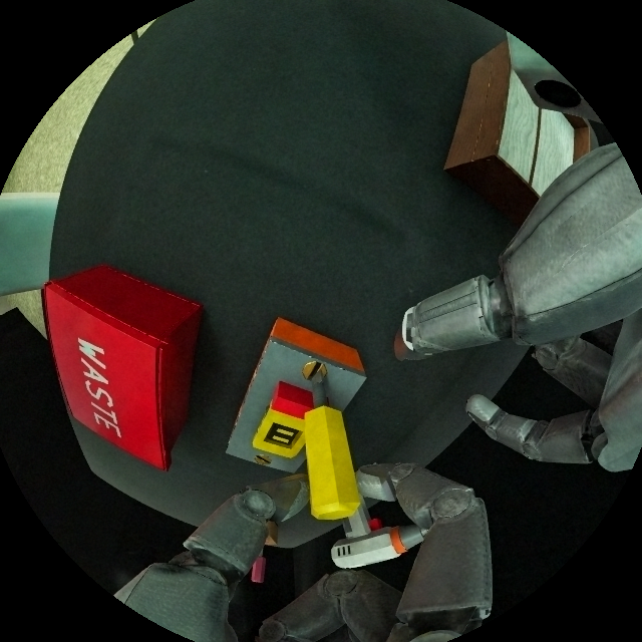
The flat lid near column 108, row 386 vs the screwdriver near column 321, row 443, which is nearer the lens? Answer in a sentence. Between the flat lid near column 108, row 386 and the screwdriver near column 321, row 443, the one closer to the camera is the screwdriver.
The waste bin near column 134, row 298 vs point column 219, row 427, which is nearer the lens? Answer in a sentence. Between the waste bin near column 134, row 298 and point column 219, row 427, the one closer to the camera is the waste bin near column 134, row 298.
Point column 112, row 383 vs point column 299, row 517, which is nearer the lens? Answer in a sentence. Between point column 112, row 383 and point column 299, row 517, the one closer to the camera is point column 112, row 383.
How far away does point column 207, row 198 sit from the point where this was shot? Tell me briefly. The depth of point column 207, row 198 is 151 millimeters.
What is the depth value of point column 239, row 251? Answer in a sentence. The range from the camera to point column 239, row 251 is 169 millimeters.
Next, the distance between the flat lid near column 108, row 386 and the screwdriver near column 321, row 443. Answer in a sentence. Between the flat lid near column 108, row 386 and the screwdriver near column 321, row 443, the distance is 162 millimeters.
